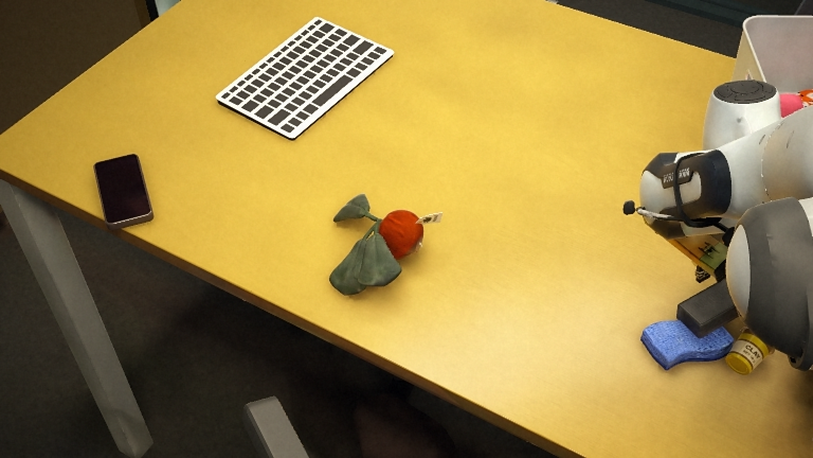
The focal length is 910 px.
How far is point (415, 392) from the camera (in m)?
2.40
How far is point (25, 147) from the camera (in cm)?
157.1
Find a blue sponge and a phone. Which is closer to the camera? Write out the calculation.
Blue sponge: pixel (669, 347), depth ≈ 124.3 cm
Phone: pixel (129, 205), depth ≈ 144.8 cm
Compare the depths: 124.3 < 144.8
Closer: blue sponge
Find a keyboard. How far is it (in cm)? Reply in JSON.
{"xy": [335, 55], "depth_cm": 172.3}
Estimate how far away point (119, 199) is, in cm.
145.6
